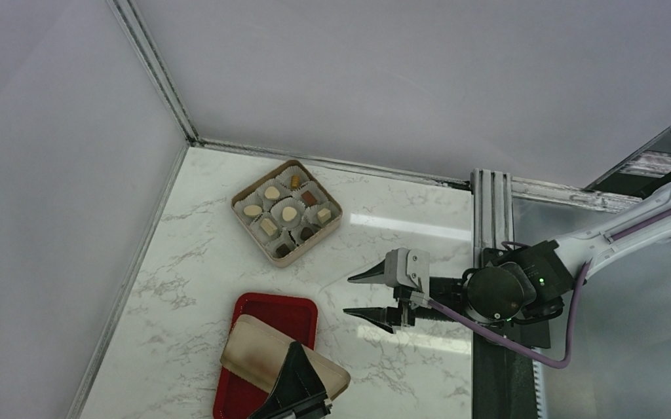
Query: Say the depth of the white paper cup at (x=285, y=177). No need to be exact. Tell me briefly.
Result: Looks like 87 centimeters.
Query: At what distance from the camera does the beige box lid at (x=249, y=340) appear? No need to be exact. Tell me briefly.
Result: Approximately 56 centimeters.
Query: Need depth of point (x=652, y=339) from the camera. No need to be exact. Tell me briefly.
Result: Depth: 75 centimeters.
Query: quick q: point (x=212, y=164) under 40 centimeters from the cam? Write 1 for yes and 0 for no.
Result: 0
Query: Depth to point (x=170, y=108), please. No need to be exact. Answer in a sentence.
Result: It's roughly 84 centimeters from the lens.
Query: Which of the two, point (x=483, y=190) or point (x=211, y=357), is further from the camera? Answer in a sentence.
Result: Point (x=483, y=190) is farther.
Query: If I'm looking through this camera, how far away is point (x=347, y=318)? No need to be exact. Tell me briefly.
Result: 75 centimeters from the camera.
